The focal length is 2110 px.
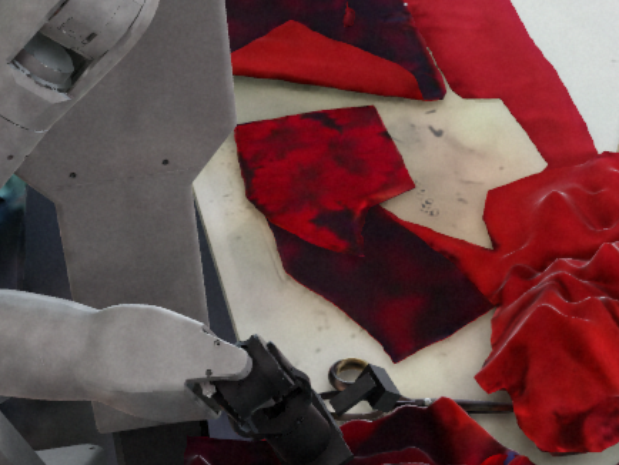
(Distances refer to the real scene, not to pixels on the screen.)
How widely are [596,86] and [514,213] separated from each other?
0.289 meters

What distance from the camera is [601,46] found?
2915 mm

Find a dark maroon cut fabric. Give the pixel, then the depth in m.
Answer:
(405,278), 2.579 m

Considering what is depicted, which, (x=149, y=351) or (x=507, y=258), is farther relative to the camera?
(x=507, y=258)

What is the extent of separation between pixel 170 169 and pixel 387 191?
41.2cm

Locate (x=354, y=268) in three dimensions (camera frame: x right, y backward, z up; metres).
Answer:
(0.055, -2.599, -0.045)

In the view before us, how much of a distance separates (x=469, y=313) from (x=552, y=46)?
1.804 ft

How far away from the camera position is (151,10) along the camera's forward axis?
2.041 metres

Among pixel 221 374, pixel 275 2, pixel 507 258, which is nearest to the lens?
pixel 221 374

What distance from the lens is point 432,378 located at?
245.4 centimetres

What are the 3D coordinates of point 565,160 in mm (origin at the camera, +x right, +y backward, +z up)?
(331, -2731, 93)

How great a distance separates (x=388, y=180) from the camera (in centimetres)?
272.2

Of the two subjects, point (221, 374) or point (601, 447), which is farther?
point (601, 447)

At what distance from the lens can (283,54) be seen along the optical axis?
291.8 cm

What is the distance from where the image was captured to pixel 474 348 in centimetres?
248.7

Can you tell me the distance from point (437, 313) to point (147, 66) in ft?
1.622

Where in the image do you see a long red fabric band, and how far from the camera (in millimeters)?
[471,42], 2935 millimeters

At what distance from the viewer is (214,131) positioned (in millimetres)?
2357

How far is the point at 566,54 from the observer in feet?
9.532
